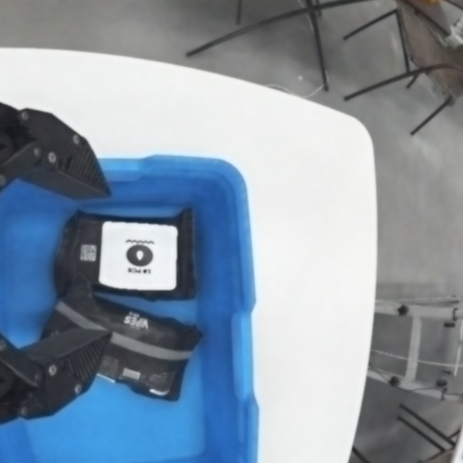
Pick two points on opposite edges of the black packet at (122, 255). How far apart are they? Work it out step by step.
Physical size ≈ 12.5 cm
Endpoints: (55, 256), (193, 254)
Size in the image = √((193 − 55)² + (256 − 254)²) = 138 px
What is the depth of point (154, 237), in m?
0.264
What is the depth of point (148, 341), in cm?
25.2
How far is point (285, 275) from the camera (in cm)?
33.9
